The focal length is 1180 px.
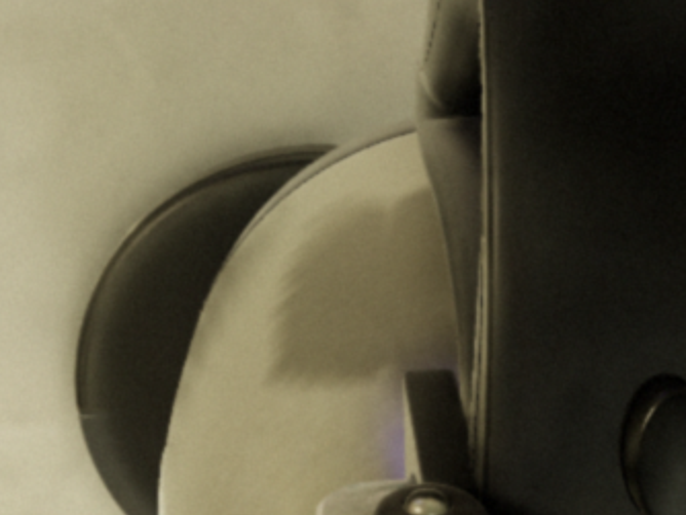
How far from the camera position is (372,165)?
0.895 feet

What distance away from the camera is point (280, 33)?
364mm

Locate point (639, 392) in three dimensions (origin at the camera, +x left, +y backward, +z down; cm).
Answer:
(-3.1, -12.2, 1.4)

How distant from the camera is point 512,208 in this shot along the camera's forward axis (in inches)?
4.86

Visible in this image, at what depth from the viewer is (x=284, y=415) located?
0.201 meters

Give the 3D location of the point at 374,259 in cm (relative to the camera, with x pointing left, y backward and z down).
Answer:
(-0.6, -22.3, 0.1)

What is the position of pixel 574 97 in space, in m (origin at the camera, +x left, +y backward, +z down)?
(-0.024, -0.124, -0.017)

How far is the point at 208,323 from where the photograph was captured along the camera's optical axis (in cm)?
26.6

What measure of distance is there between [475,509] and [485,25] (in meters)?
0.052

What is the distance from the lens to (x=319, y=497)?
7.18 inches

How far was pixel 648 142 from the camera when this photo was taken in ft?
0.403

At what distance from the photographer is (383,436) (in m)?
0.183

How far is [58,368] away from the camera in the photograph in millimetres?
397
